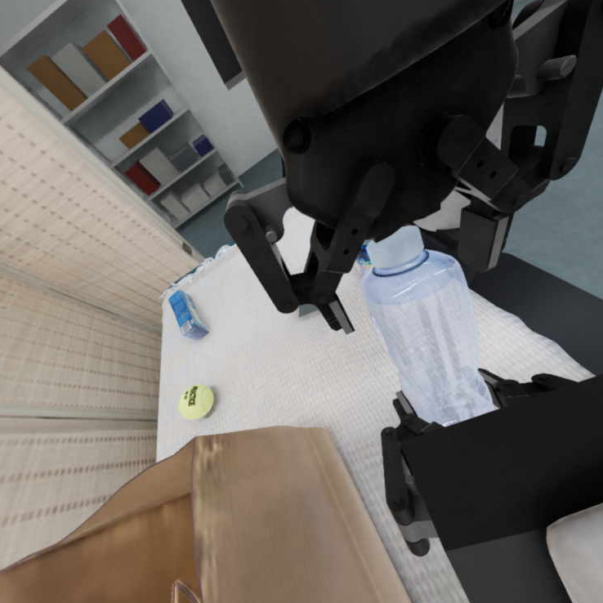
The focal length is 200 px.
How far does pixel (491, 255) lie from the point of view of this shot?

113 mm.

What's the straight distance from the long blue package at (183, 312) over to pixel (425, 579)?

674 mm.

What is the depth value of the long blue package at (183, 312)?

602 mm.

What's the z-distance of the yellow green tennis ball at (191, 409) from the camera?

408 mm.

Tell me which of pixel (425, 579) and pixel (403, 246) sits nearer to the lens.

Pixel (403, 246).

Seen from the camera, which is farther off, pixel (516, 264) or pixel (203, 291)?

Pixel (516, 264).

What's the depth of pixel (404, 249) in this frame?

110 mm.

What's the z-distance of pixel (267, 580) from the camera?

112 mm.

